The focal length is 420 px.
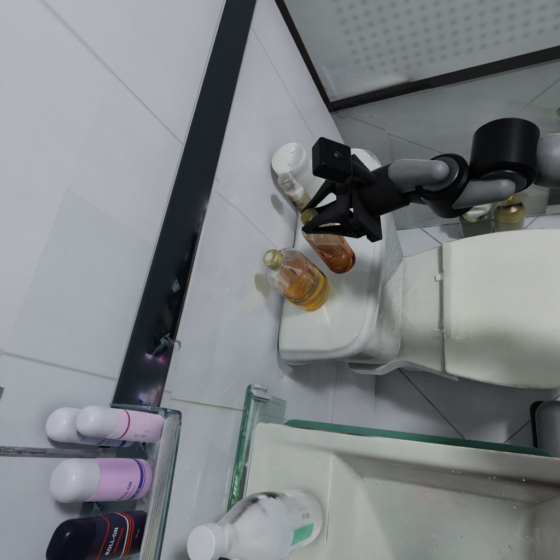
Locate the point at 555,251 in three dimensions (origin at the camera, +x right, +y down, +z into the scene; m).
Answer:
(0.596, -0.061, 0.904)

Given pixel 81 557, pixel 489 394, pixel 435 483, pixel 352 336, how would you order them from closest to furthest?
pixel 81 557
pixel 435 483
pixel 352 336
pixel 489 394

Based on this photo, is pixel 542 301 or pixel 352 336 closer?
pixel 352 336

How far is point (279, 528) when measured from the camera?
1.376 feet

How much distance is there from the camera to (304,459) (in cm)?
56.5

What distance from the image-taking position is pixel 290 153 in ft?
2.418

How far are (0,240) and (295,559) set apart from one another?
0.490 metres

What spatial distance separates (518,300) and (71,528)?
0.902 meters

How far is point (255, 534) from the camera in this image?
0.396 meters

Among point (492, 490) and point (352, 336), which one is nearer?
point (492, 490)

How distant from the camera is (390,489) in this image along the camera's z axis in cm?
55.1

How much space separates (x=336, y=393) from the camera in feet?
3.383

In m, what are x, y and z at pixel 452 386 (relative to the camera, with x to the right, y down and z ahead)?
(0.518, 0.319, 1.256)

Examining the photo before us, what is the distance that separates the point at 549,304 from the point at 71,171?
2.982ft

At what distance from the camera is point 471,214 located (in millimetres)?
1258

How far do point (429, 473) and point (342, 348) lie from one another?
23.2 cm

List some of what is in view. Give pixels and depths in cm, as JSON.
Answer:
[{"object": "lilac toiletry bottle", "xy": [130, 485], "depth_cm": 36.9}, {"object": "pink roll-on bottle", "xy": [152, 430], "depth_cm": 39.2}, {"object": "white bottle", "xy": [244, 534], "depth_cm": 38.7}]

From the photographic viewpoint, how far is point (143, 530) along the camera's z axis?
0.367 m
